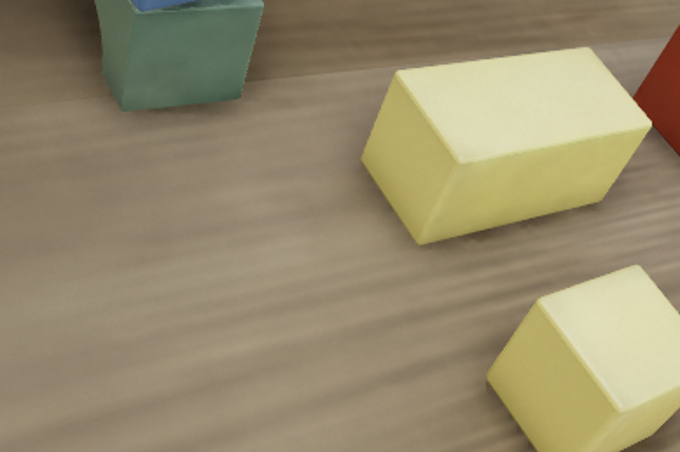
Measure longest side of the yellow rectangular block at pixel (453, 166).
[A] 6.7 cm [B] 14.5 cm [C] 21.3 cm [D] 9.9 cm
[A]

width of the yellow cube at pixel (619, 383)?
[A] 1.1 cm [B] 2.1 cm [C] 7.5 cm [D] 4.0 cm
[D]

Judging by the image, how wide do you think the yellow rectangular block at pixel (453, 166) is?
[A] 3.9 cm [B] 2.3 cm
[A]

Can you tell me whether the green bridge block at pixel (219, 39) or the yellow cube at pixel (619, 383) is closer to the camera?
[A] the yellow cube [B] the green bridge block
[A]

